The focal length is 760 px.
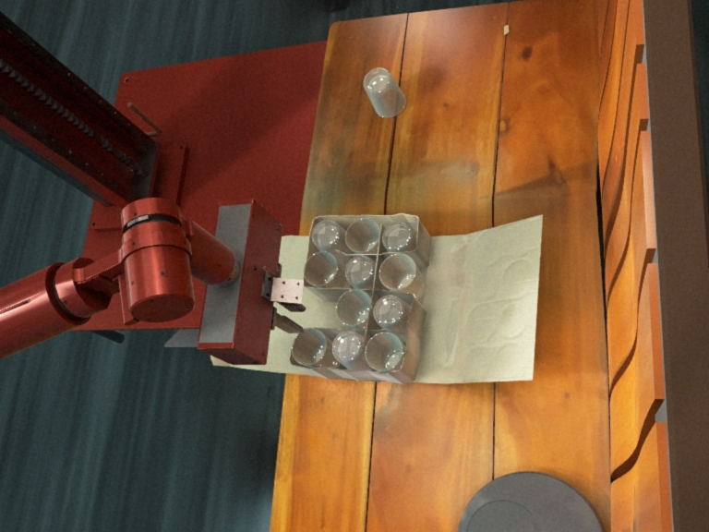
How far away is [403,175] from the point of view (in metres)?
1.09

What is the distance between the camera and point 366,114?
1.15 metres

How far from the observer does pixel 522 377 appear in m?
0.86

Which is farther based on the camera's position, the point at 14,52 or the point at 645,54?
the point at 14,52

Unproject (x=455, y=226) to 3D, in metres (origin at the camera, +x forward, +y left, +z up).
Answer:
(1.032, -0.138, 0.054)

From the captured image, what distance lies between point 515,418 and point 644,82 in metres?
0.51

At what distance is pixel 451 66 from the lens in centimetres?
112.4

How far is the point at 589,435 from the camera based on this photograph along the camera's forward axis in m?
0.88

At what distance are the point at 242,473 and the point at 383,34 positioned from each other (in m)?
0.87

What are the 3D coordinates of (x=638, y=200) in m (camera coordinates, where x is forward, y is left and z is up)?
(0.531, -0.199, 0.046)

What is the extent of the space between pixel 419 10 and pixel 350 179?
2.556ft

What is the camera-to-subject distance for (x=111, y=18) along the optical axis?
6.862ft

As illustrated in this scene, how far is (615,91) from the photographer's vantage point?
72.7 cm

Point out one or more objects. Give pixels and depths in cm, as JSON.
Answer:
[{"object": "clear cup", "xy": [384, 102], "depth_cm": 109.7}]

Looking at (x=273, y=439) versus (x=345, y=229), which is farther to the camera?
(x=273, y=439)

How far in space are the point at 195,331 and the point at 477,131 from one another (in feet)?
2.34

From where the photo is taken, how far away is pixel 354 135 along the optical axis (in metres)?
1.14

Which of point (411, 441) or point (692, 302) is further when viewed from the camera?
point (411, 441)
